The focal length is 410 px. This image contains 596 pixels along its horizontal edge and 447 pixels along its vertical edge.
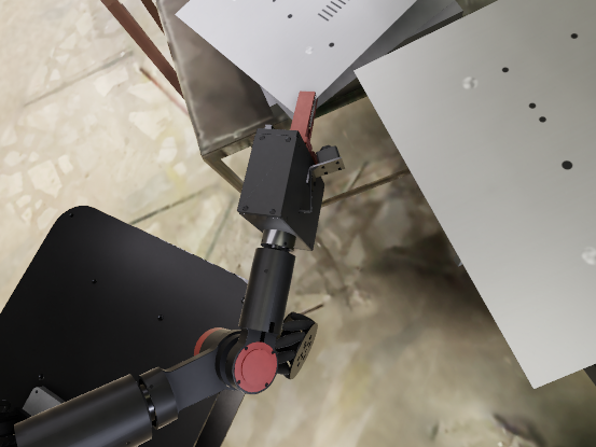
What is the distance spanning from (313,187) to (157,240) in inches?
22.07

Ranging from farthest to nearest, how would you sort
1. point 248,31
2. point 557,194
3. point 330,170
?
point 248,31, point 330,170, point 557,194

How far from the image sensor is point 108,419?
0.340 metres

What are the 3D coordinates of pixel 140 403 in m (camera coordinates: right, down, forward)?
(-0.134, 0.153, 0.355)

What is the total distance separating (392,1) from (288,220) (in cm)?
30.7

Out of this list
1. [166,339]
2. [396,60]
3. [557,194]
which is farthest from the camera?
[166,339]

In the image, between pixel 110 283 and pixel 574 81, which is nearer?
pixel 574 81

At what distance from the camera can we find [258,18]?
0.534 meters

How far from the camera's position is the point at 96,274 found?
919 mm

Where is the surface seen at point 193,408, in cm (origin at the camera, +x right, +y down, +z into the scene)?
(-19.8, 35.1, 79.1)

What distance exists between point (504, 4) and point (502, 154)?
0.427 feet

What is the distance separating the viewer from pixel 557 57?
11.85 inches

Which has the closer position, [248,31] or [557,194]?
[557,194]

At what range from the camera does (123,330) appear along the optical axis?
0.867m

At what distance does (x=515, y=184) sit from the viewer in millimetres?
282

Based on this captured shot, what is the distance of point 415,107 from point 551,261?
0.144 m

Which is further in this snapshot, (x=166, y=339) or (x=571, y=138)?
(x=166, y=339)

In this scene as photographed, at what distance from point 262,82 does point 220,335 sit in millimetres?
301

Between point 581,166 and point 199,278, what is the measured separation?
2.372 ft

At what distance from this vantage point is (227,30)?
1.775 feet

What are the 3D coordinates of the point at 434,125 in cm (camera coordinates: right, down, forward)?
(10.3, -7.4, 30.7)

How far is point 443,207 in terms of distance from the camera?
0.289 m

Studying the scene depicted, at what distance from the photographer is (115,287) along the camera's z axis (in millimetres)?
900
